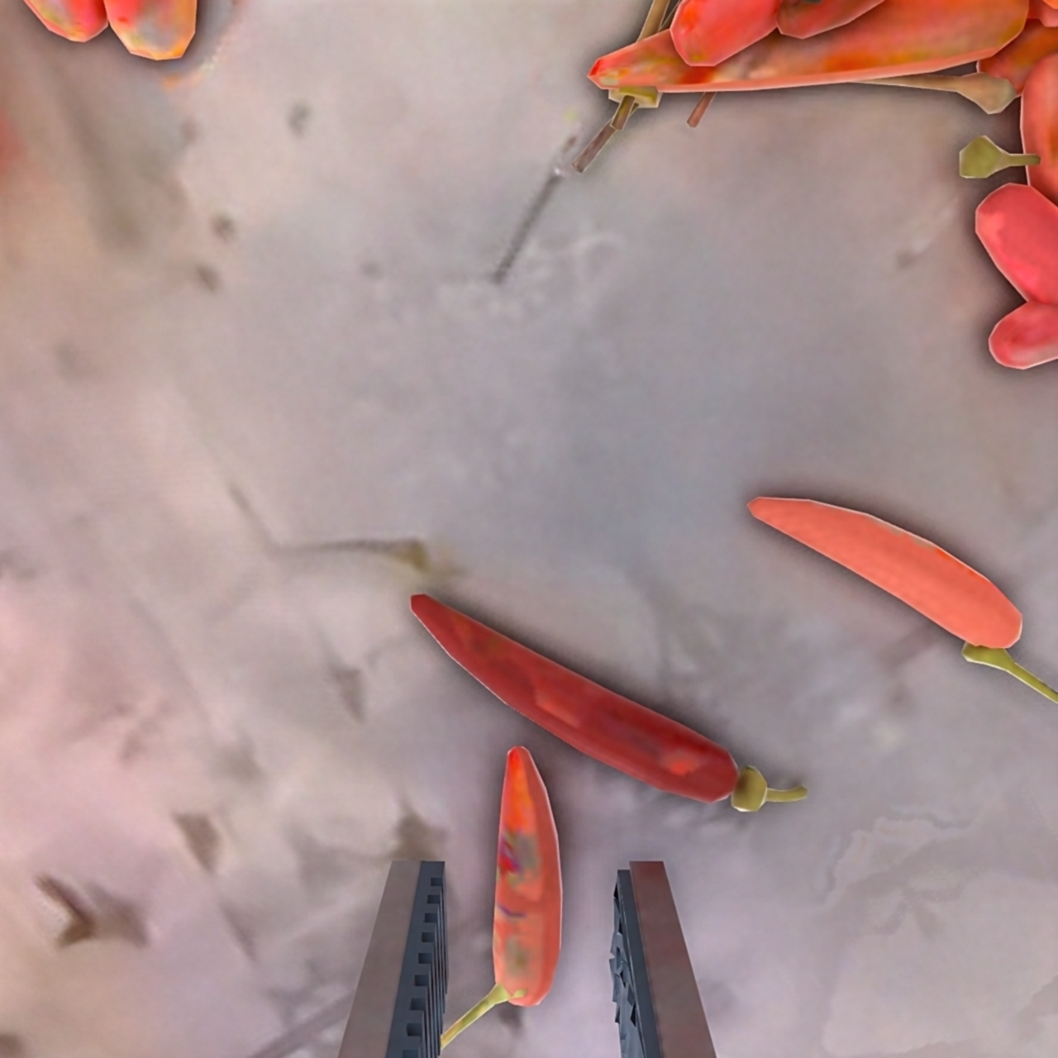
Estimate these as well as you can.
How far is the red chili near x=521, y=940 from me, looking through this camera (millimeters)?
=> approx. 152 mm
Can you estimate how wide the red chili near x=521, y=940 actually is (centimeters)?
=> approx. 1.2 cm
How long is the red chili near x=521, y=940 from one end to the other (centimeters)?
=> approx. 4.5 cm
